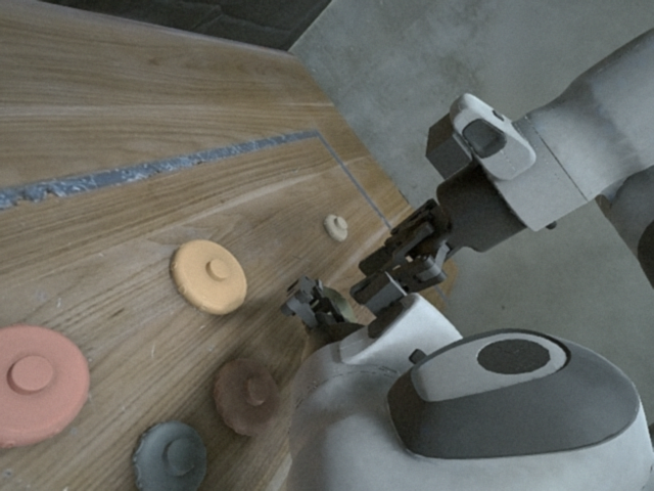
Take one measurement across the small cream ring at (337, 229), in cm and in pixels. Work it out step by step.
Actual size ≈ 5.2 cm
Opposite edges: (325, 216), (346, 237)
Size in the image = √((346 - 325)² + (237 - 216)²) = 30 px
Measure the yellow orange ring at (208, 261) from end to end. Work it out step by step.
Actual size ≈ 9.3 cm
Opposite edges: (178, 246), (238, 306)
Size in the image = √((238 - 178)² + (306 - 246)²) = 85 px
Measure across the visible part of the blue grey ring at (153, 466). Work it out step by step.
Actual size ≈ 5.8 cm
Opposite edges: (132, 455), (206, 455)
Size in the image = 206 - 132 = 74 px
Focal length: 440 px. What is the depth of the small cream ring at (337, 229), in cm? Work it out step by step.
Depth = focal length · actual size / size in the image = 440 · 5.2 / 30 = 76.3 cm
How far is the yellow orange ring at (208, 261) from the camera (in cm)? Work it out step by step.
Depth = focal length · actual size / size in the image = 440 · 9.3 / 85 = 48.1 cm
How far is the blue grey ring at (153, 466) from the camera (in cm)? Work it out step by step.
Depth = focal length · actual size / size in the image = 440 · 5.8 / 74 = 34.5 cm
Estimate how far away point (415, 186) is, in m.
1.181
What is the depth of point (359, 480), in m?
0.182
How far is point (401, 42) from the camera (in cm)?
109.4
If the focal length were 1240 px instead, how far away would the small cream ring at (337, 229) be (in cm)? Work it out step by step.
Depth = focal length · actual size / size in the image = 1240 · 5.2 / 30 = 214.9 cm
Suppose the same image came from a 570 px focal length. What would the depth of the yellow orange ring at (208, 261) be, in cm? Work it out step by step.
Depth = focal length · actual size / size in the image = 570 · 9.3 / 85 = 62.4 cm
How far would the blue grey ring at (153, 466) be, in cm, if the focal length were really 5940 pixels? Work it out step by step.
Depth = focal length · actual size / size in the image = 5940 · 5.8 / 74 = 465.6 cm
